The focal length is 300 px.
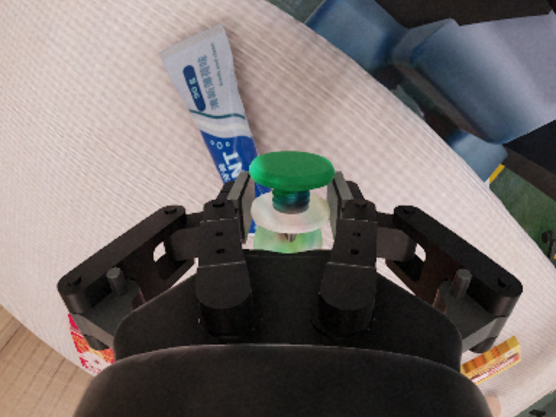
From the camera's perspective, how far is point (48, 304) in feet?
1.31

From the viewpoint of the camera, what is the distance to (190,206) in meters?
0.28

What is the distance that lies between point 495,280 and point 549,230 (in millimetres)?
1626

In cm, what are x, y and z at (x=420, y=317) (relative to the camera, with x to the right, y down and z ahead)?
(3.3, 2.6, 6.2)

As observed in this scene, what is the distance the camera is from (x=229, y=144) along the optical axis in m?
0.21

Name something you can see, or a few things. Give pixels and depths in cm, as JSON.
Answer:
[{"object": "feather shuttlecock", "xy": [298, 209], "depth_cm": 14.3}, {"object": "toothpaste tube", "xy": [209, 74], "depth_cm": 20.1}]

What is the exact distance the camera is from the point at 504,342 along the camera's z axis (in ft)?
1.14

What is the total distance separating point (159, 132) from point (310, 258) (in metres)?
0.21

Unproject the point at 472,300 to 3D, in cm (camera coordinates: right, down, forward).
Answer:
(5.5, 2.8, 7.2)

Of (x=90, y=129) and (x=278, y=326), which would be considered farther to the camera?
(x=90, y=129)

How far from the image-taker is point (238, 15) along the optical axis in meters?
0.20

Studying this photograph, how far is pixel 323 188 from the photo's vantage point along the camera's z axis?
259 mm

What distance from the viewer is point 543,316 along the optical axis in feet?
1.06

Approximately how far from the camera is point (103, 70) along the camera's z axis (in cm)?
22.5

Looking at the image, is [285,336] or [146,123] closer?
[285,336]

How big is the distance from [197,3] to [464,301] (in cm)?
25.4

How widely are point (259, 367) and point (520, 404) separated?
912 mm

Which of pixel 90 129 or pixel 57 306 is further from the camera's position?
pixel 57 306
